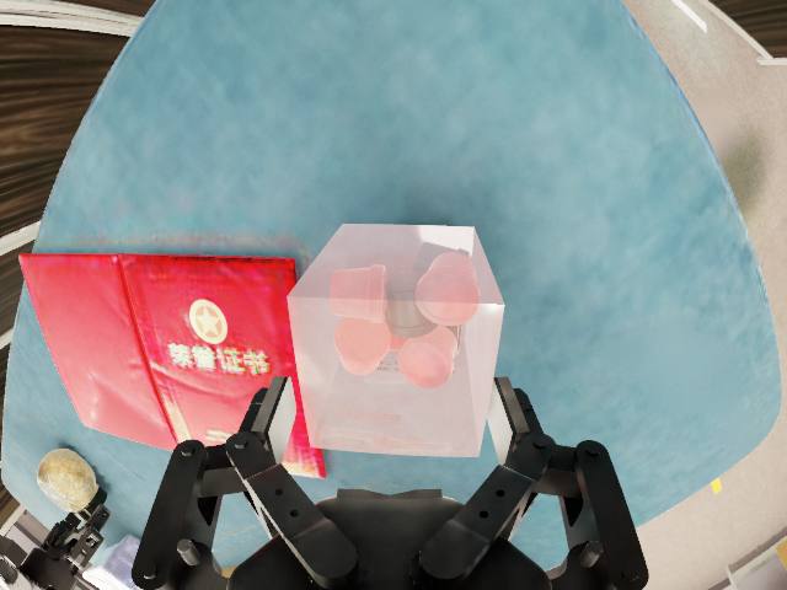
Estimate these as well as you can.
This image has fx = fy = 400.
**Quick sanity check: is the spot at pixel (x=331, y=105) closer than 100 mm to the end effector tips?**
no

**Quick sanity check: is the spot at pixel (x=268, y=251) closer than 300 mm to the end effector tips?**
yes

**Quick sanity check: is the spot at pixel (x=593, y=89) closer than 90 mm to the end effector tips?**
no

